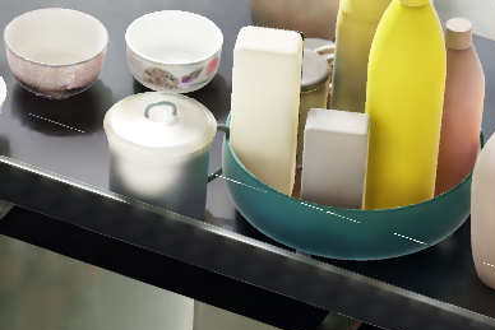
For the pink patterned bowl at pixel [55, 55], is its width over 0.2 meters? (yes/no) no
